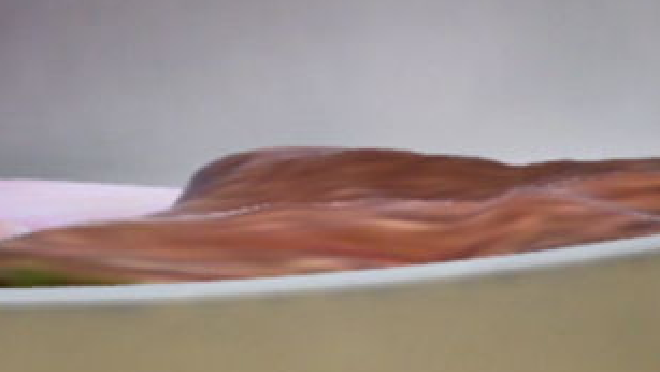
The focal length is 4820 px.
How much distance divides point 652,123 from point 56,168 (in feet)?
0.244

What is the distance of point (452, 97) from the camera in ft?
1.994

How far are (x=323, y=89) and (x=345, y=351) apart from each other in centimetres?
18.8

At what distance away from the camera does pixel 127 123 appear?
1.986 ft

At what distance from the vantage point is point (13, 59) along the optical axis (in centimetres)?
60.2

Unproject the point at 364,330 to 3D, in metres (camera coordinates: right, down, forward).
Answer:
(0.003, 0.013, 0.422)

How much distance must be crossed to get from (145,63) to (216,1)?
1.2cm

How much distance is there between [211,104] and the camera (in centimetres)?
60.8

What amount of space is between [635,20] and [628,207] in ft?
0.372

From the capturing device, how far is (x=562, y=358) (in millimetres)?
426

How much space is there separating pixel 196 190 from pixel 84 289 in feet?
0.353

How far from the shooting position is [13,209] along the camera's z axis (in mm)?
573

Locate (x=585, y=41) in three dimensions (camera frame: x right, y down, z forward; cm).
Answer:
(3.2, -1.8, 60.4)

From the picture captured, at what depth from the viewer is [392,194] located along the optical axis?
1.696 ft

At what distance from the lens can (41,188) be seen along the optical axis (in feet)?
1.925

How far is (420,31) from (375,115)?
12 millimetres

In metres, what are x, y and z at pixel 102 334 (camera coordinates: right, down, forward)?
(-0.020, 0.013, 0.424)

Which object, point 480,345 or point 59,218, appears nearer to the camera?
point 480,345

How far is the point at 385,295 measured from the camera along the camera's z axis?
0.421 meters
